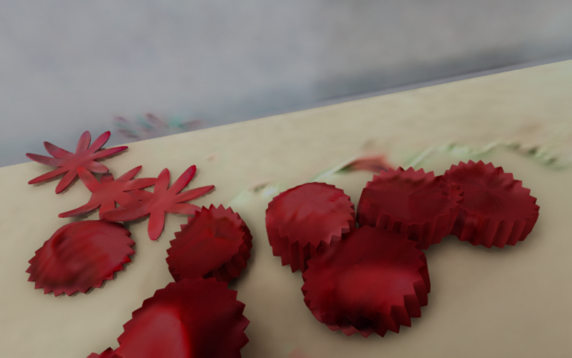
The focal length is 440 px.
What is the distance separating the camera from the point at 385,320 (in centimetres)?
18.1

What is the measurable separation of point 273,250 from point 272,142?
0.102 m

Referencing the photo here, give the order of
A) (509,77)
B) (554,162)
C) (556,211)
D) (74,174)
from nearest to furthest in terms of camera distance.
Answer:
(556,211) → (554,162) → (74,174) → (509,77)

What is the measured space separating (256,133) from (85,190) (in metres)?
0.118

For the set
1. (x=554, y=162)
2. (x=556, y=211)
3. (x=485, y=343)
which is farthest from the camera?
(x=554, y=162)

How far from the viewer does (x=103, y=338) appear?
0.646 ft

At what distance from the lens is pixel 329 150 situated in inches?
11.46

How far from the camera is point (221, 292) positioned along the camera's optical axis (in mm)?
166

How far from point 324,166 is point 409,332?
0.392 ft

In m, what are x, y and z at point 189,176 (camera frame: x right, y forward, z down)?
(-0.060, 0.277, -0.002)

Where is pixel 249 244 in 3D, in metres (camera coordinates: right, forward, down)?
(-0.019, 0.224, 0.033)

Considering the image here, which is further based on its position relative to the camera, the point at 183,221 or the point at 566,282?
the point at 183,221

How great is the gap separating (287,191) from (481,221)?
0.312 feet

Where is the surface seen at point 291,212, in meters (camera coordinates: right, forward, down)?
(0.003, 0.215, 0.016)

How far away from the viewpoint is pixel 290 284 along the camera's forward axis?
21.1 centimetres

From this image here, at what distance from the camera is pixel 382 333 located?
0.603ft

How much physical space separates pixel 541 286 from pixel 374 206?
82mm

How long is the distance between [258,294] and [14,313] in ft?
0.383

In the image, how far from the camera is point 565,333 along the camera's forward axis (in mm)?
182

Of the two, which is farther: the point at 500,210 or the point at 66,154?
the point at 66,154

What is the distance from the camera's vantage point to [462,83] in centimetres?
34.4

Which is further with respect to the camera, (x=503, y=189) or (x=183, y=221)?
(x=183, y=221)

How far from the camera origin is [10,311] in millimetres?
212
